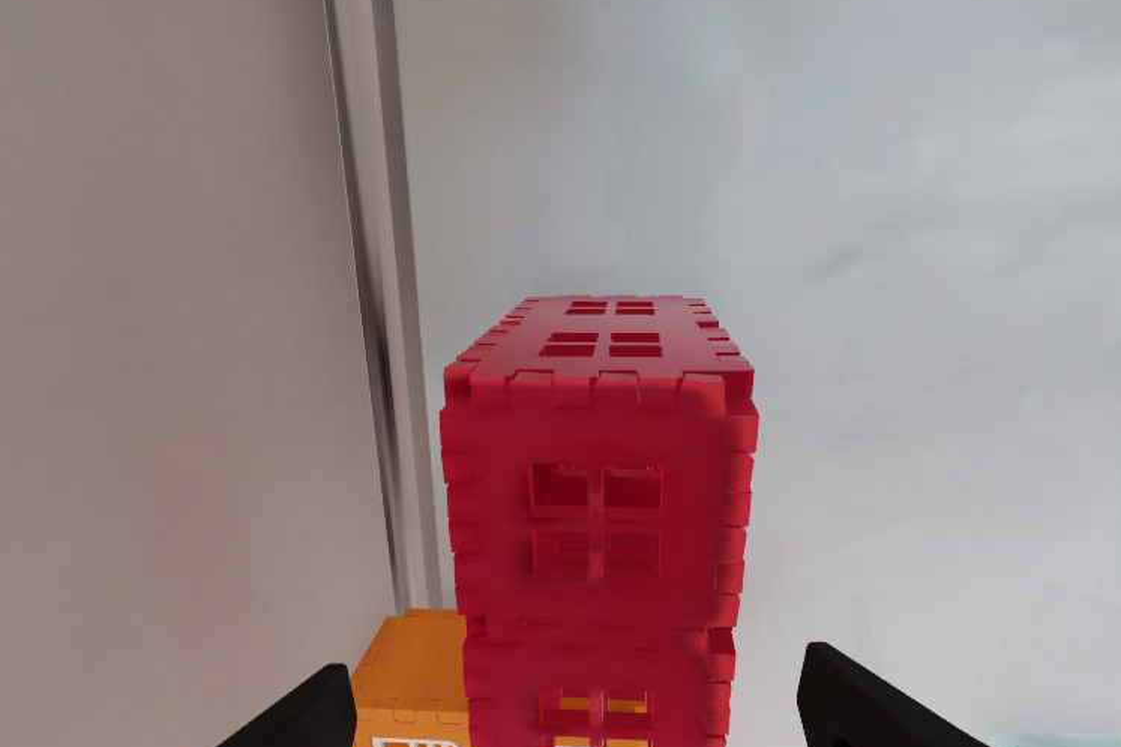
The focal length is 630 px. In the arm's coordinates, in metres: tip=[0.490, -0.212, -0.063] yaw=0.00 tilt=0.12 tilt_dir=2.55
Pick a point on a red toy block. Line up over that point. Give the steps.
Red toy block: at (662, 434)
Going straight down, the gripper lands at: (582, 639)
Offset right in the image ≈ 0.013 m
Offset up in the image ≈ 0.042 m
Image right, in the arm's axes = (cos(yaw), sin(yaw)) = (cos(0.00), sin(0.00)) = (1.000, 0.000)
Image up, in the arm's axes = (-sin(yaw), cos(yaw)) = (0.000, 1.000)
Move = offset right × image right + offset up × image up = 0.013 × (1.000, 0.000) + 0.042 × (0.000, 1.000) = (0.013, 0.042) m
New position = tip + move = (0.490, -0.212) + (0.013, 0.042) = (0.503, -0.170) m
Length of the move = √(0.013² + 0.042²) = 0.044 m
Already lined up (within 0.02 m)? 0.044 ≥ 0.02, so no
